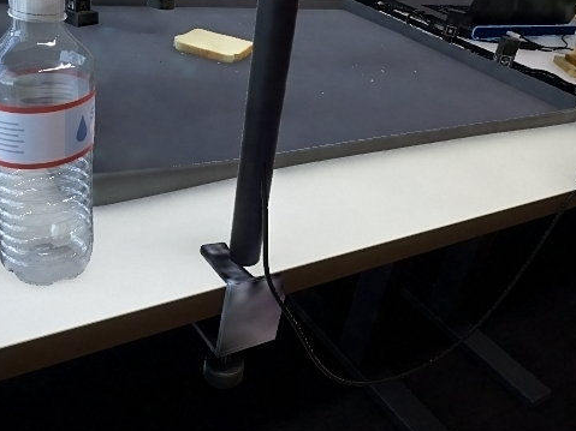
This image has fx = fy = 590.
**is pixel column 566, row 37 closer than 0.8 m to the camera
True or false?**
false

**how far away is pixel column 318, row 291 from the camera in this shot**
1.654 m

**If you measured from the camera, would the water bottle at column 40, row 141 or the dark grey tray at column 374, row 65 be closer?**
the water bottle

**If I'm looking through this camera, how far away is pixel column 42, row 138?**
0.339 m

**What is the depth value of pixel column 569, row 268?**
1.998 m

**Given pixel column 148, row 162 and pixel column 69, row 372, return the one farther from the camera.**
pixel column 69, row 372

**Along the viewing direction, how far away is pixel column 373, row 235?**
0.540 m

